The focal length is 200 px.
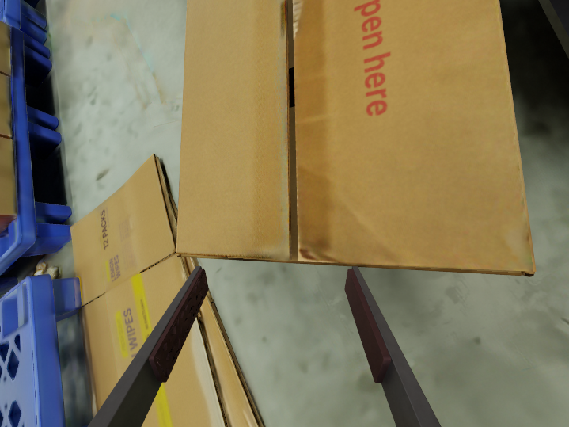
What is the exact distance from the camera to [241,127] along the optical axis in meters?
0.198

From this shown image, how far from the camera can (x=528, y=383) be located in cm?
25.5

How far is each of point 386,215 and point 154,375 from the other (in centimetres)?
15.7

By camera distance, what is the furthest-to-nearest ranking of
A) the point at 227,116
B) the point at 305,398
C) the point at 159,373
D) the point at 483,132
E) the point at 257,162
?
1. the point at 305,398
2. the point at 227,116
3. the point at 257,162
4. the point at 483,132
5. the point at 159,373

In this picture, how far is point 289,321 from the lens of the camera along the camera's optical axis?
0.392 meters

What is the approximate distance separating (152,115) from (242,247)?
66.8 cm

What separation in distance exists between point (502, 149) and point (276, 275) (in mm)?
369

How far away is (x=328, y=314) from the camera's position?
0.363 m

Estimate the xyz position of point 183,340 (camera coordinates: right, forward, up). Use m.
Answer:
(-0.052, 0.105, -0.066)

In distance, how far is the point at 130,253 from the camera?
0.558 m

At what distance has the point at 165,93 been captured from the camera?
23.85 inches

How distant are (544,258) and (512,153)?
0.266 m

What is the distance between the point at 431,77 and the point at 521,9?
356mm

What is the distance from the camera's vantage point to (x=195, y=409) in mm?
426

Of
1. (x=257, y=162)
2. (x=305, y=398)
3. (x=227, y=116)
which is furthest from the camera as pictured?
(x=305, y=398)

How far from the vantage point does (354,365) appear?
339mm

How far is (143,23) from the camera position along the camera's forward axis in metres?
0.684

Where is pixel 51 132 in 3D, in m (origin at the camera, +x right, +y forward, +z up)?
(-0.968, 0.834, 0.337)

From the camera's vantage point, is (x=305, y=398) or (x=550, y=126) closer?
(x=550, y=126)

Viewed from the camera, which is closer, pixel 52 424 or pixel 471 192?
pixel 471 192

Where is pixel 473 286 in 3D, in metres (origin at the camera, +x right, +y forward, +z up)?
(0.277, 0.283, -0.106)

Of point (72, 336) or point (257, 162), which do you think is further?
point (72, 336)

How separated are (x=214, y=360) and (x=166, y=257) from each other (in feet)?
0.869
